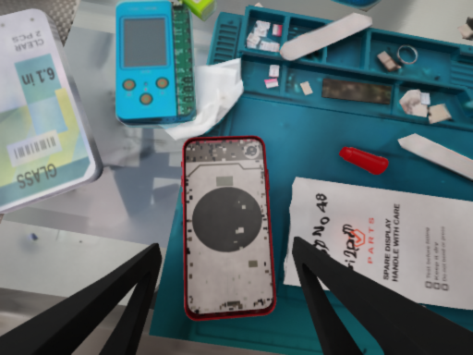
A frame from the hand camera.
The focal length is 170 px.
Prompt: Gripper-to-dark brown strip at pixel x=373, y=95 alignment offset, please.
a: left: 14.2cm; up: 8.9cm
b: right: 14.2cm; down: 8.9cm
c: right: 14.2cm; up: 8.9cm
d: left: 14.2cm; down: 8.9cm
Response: c

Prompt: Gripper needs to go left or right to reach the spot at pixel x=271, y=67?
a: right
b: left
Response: a

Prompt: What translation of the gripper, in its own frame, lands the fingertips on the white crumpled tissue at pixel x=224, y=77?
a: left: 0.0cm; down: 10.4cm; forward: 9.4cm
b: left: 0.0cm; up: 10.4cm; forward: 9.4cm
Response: b

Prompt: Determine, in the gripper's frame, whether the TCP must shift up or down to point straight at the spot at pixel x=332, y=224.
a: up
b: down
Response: b

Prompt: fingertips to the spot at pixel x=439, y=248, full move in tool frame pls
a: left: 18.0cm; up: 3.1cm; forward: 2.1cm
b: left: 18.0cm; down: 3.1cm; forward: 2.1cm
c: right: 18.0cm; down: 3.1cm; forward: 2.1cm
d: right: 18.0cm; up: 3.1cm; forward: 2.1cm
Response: c

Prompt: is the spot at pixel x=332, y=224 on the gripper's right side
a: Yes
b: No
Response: a

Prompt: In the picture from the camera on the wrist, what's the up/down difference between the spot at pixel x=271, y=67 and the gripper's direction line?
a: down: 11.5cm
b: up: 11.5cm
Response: b

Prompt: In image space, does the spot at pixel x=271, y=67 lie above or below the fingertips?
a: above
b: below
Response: a

